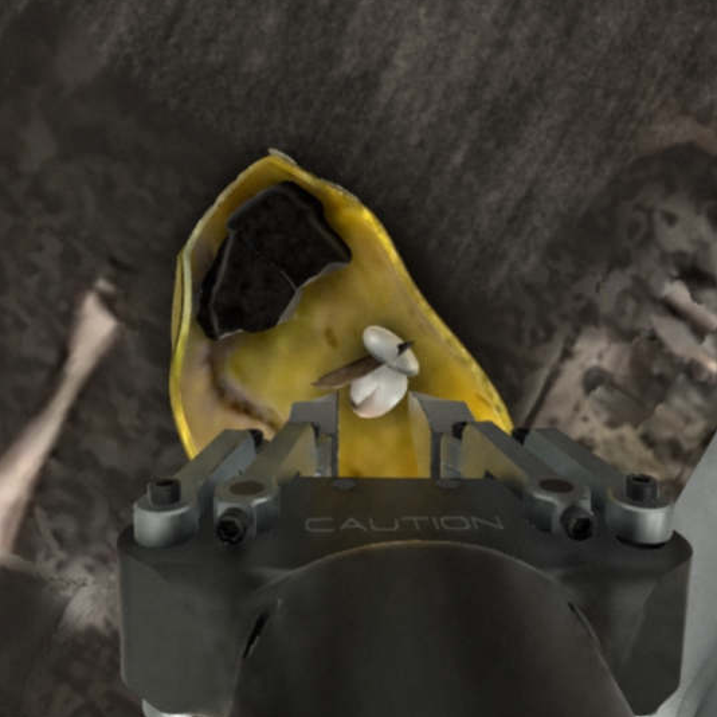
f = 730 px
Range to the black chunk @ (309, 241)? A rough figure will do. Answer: 22 cm
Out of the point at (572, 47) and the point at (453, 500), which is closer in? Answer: the point at (453, 500)
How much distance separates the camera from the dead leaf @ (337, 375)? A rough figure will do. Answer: 24 cm
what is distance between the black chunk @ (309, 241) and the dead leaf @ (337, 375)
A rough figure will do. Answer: 5 cm
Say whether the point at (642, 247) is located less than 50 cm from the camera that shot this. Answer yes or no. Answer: yes
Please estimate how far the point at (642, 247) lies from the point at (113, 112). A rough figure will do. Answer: 18 cm
